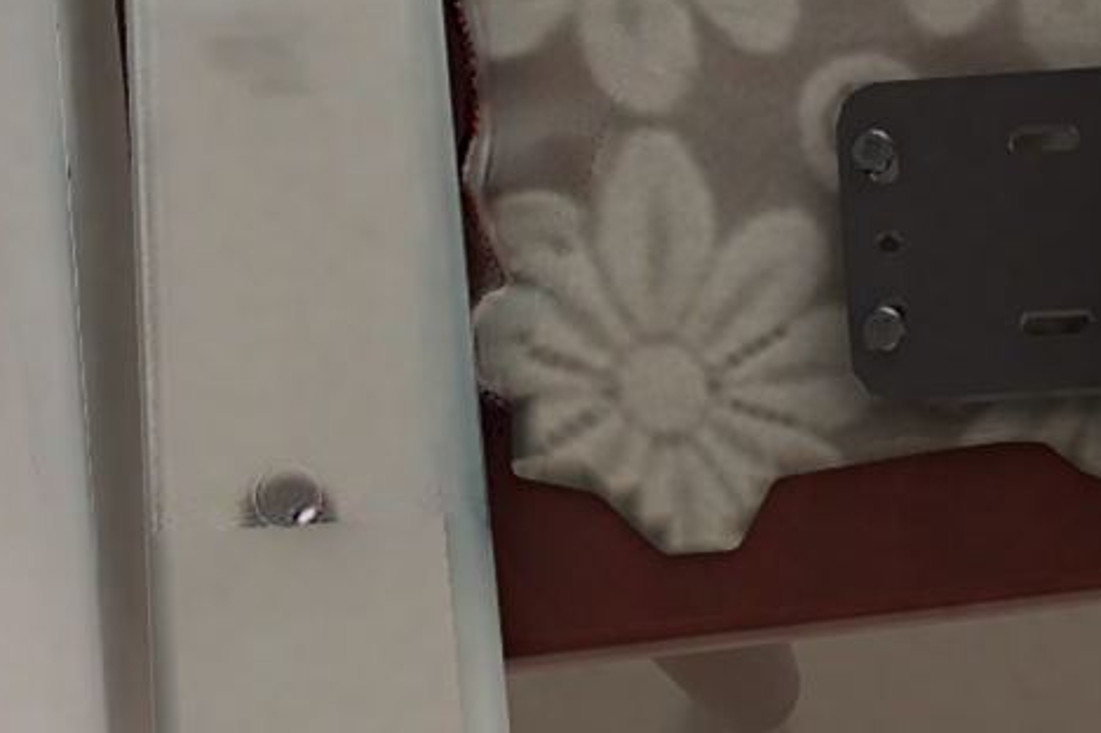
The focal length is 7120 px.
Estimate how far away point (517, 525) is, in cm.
156.1
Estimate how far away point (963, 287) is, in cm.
153.5
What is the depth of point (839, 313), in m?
1.56
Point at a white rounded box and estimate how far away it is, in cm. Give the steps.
Position in the image: (336, 595)
Endpoints: (141, 390), (476, 372)
Span in pixels = √((476 - 141)² + (390 - 372)²) = 335 px
Physical span ≈ 7.3 cm
Distance = focal length × physical span / span in pixels = 7120 × 7.3 / 335 = 155.2 cm
